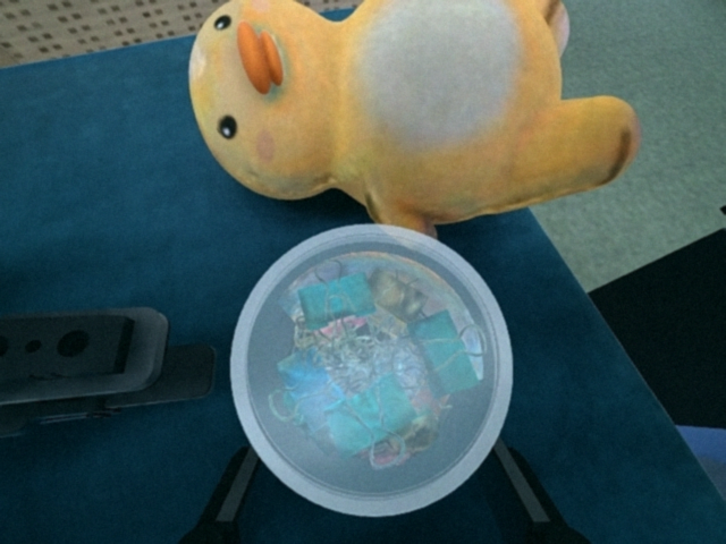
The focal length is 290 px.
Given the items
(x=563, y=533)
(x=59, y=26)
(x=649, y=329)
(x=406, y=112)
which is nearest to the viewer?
(x=563, y=533)

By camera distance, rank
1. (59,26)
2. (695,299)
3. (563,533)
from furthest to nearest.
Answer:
(59,26) → (695,299) → (563,533)

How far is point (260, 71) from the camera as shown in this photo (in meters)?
0.115

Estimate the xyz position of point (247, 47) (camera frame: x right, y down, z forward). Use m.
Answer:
(-0.044, -0.086, 0.111)

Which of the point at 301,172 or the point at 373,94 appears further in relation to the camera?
the point at 301,172

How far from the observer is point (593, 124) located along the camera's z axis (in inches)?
4.24

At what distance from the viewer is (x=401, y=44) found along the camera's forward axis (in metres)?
0.116

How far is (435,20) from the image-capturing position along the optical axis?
0.113m

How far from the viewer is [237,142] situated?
14.1 centimetres

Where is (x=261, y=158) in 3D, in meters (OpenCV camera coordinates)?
(-0.051, -0.058, 0.146)

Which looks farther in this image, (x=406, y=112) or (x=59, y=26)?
(x=59, y=26)

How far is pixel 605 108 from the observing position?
10.8 cm

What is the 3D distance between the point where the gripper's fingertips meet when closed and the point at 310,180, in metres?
0.136

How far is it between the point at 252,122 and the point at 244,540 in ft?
0.523

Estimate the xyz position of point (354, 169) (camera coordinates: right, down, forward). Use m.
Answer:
(-0.004, -0.051, 0.145)

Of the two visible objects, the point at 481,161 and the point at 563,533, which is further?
the point at 481,161

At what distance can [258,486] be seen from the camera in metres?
0.101

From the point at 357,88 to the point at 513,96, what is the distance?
0.064 m

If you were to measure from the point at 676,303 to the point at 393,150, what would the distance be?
0.972 ft

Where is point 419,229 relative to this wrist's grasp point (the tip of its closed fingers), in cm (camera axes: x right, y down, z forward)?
(2.4, -9.7, 2.2)

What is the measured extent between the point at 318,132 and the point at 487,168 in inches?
3.22

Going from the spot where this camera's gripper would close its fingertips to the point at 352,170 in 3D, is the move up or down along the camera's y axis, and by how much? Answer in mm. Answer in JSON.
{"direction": "up", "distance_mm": 126}

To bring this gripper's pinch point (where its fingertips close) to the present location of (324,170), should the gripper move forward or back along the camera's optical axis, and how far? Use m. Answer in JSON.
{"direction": "forward", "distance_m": 0.030}

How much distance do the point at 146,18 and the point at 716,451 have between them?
1.040 meters

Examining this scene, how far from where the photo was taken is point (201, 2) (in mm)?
536

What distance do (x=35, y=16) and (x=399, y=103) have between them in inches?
28.91

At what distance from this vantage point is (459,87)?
11.3 centimetres
